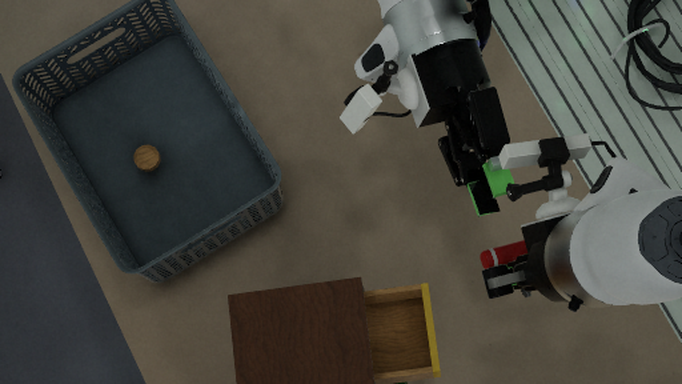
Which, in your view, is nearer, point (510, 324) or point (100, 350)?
point (510, 324)

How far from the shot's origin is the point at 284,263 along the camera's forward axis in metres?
1.748

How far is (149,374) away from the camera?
172.6 centimetres

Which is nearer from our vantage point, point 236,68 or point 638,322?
point 638,322

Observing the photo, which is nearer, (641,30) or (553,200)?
(553,200)

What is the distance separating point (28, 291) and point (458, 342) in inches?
49.10

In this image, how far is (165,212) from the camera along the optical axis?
177.0 cm

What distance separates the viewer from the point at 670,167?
189.1 centimetres

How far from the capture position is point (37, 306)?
8.822ft

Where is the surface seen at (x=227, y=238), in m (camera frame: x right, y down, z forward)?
(-0.143, 0.058, 1.738)

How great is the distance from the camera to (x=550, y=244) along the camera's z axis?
3.946 ft

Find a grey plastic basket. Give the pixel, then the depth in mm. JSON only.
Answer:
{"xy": [204, 194], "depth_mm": 1772}

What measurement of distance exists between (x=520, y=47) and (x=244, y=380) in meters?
0.719

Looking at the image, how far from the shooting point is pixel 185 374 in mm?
1722

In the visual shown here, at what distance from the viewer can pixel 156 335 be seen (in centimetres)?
173.8

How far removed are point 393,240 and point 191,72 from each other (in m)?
0.348

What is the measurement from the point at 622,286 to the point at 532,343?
2.024 feet

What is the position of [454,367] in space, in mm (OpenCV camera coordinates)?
(139, 214, 1696)
